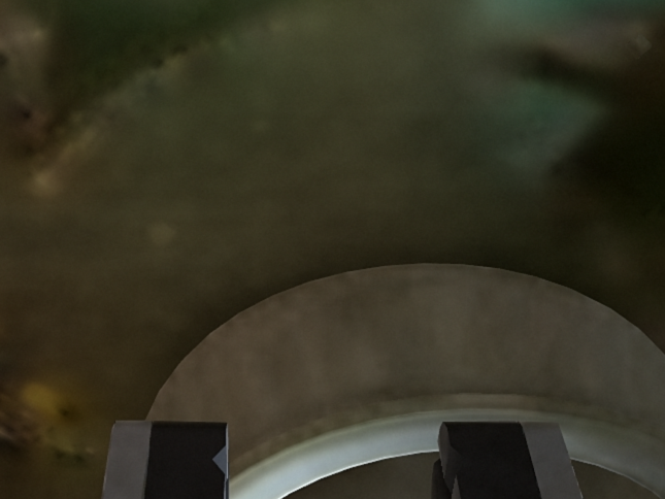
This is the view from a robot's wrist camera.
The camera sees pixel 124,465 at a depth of twelve centimetres.
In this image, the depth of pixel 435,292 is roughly twenty-one centimetres.
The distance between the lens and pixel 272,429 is nineteen centimetres.
